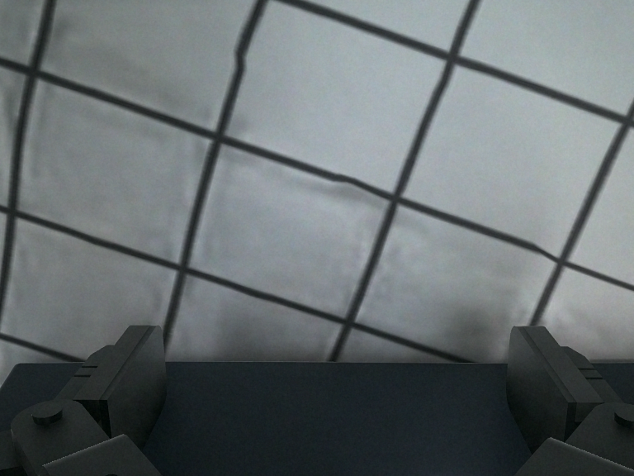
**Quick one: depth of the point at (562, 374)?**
4.8 in

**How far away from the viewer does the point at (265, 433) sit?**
5.6 in

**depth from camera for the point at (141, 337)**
5.5 in

